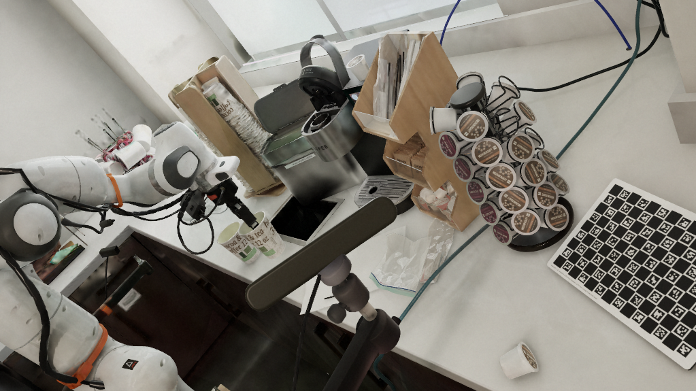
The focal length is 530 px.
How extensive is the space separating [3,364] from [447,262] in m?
2.277

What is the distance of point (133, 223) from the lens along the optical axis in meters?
2.513

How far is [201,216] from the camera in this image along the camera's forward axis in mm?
1251

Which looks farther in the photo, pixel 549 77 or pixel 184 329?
pixel 184 329

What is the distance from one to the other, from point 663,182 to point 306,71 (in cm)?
79.4

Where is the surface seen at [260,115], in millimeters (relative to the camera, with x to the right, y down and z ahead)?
(-271, -246, 1646)

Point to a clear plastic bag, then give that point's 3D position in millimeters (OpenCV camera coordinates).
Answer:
[403,270], at (120, 164, 1165)

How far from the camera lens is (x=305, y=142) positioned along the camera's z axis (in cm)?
151.6

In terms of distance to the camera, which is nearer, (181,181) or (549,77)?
(181,181)

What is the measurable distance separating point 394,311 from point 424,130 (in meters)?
0.384

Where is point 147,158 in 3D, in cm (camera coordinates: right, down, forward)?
(-96.1, -18.0, 255.9)

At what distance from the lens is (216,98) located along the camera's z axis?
5.525ft

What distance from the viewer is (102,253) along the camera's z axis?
1.402m

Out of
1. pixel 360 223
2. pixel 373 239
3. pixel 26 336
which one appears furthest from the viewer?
pixel 373 239

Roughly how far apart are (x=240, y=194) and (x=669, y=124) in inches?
56.77

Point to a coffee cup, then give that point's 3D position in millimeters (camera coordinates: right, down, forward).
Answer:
[268,245], at (-212, 132, 1417)

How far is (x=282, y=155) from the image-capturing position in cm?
155.7

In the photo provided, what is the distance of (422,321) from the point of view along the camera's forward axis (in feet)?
3.481

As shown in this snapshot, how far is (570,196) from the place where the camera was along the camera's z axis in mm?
1080
